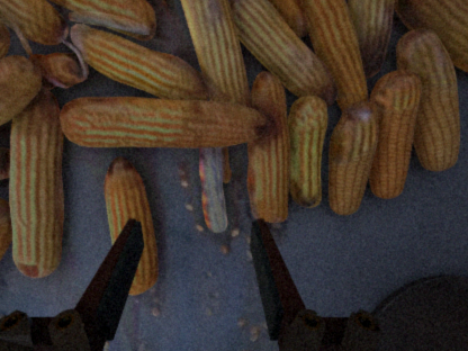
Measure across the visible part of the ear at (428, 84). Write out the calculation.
True span: about 16.6 cm
Edge pixels: (417, 29), (447, 169)
Span in pixels = sqrt((447 - 417)^2 + (169 - 29)^2) = 143 px
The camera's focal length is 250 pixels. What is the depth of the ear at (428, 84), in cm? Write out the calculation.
Distance from the camera = focal length * true span / span in pixels = 250 * 16.6 / 143 = 29.0 cm
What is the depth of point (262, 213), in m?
0.281
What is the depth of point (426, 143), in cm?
30.1
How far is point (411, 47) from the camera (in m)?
0.292
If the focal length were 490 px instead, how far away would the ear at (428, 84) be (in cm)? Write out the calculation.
Distance from the camera = focal length * true span / span in pixels = 490 * 16.6 / 143 = 56.9 cm
